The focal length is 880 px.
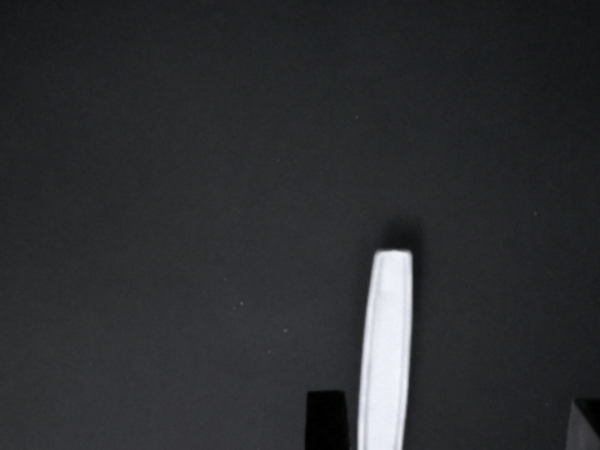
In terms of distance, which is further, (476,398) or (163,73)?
(476,398)

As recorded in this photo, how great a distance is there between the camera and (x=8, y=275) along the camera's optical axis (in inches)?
8.80

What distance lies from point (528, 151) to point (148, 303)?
10.2cm

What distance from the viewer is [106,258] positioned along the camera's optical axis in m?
0.222

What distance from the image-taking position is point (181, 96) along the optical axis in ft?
0.677

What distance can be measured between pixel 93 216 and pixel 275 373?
0.207 ft

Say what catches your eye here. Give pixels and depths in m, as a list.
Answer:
- white spoon [388,361]: 0.229 m

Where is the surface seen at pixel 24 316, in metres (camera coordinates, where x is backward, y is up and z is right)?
(-0.228, -0.024, -0.071)

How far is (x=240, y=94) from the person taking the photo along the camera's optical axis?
0.206 metres

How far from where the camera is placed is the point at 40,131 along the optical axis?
21.0 centimetres

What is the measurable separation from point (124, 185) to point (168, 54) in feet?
0.112

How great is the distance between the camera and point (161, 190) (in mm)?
215

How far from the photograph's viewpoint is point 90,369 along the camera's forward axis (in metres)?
0.234

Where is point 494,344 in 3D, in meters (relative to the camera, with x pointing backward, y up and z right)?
(-0.232, -0.032, 0.051)

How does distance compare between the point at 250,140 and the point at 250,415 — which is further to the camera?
the point at 250,415

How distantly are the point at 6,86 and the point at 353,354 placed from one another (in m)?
0.109

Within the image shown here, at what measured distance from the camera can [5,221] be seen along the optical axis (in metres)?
0.218
